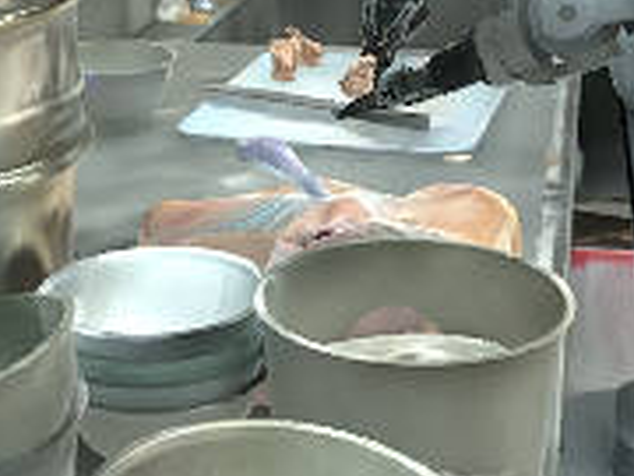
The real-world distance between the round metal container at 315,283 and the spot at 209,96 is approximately 0.867 m.
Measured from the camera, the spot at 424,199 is 1.055 m away.
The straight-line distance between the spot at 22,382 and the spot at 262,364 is 0.252 m.
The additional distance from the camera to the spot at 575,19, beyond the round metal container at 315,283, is 0.465 m.
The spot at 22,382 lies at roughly 0.698 m from the camera.
